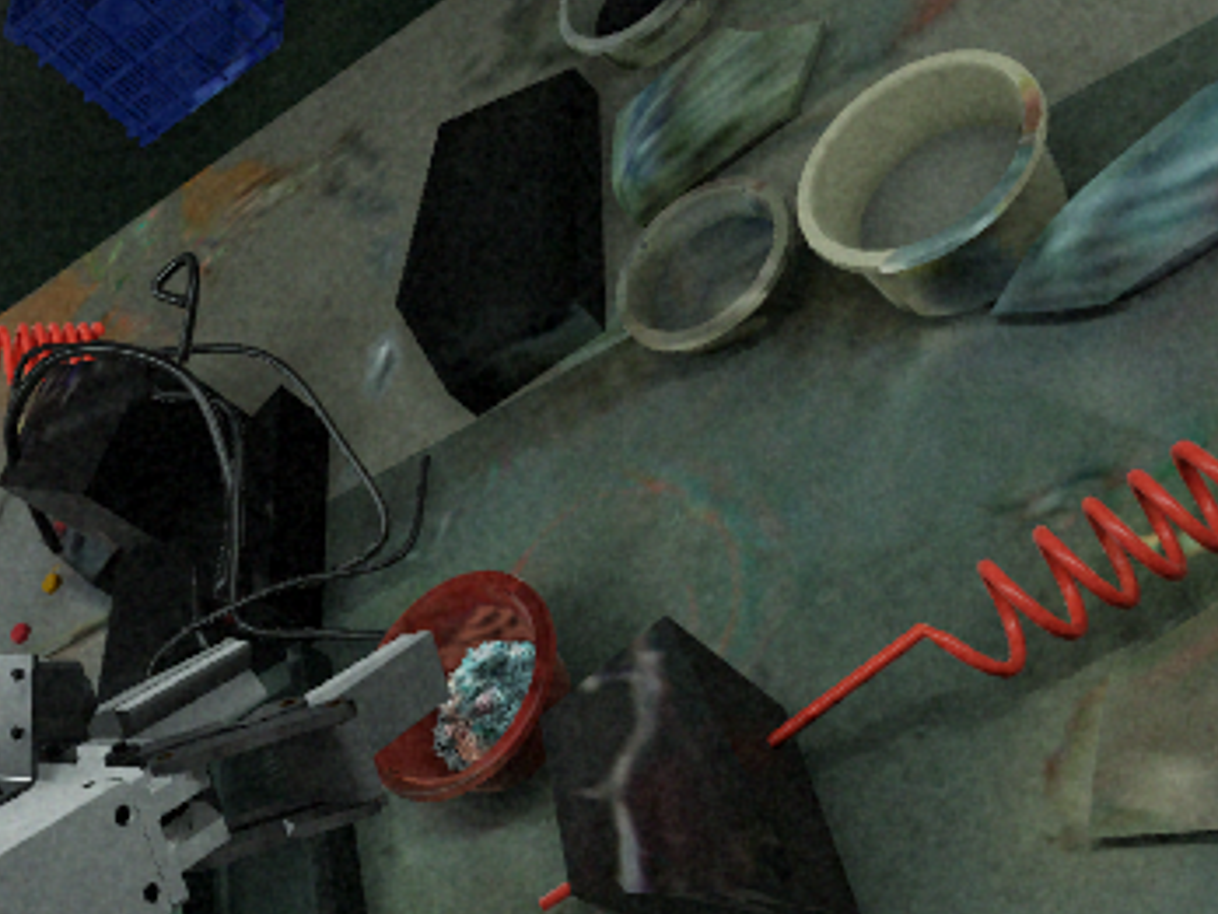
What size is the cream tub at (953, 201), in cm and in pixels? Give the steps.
Actual span: about 16.4 cm
Edge pixels: (867, 276), (1021, 63)
Span in the image = sqrt((1021 - 867)^2 + (276 - 63)^2) = 263 px
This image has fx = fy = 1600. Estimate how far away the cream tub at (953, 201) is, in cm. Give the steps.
Depth = focal length * actual span / span in the image = 1600 * 16.4 / 263 = 99.8 cm
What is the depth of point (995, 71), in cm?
102.1
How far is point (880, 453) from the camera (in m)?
1.052
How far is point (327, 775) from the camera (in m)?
0.445
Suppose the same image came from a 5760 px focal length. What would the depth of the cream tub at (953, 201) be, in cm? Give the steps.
Depth = focal length * actual span / span in the image = 5760 * 16.4 / 263 = 359.2 cm
